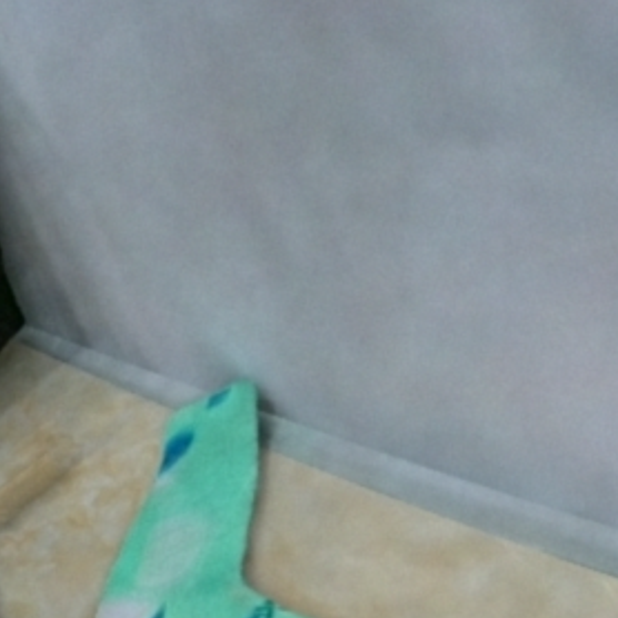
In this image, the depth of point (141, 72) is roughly 37.8 cm.
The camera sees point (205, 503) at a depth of 41.0 cm.
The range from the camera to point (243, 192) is 37.5 cm.
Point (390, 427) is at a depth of 40.5 cm.
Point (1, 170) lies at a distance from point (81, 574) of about 43.4 cm.
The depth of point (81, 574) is 40.0 cm.
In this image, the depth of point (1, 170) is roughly 63.0 cm.
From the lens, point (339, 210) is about 32.9 cm away.
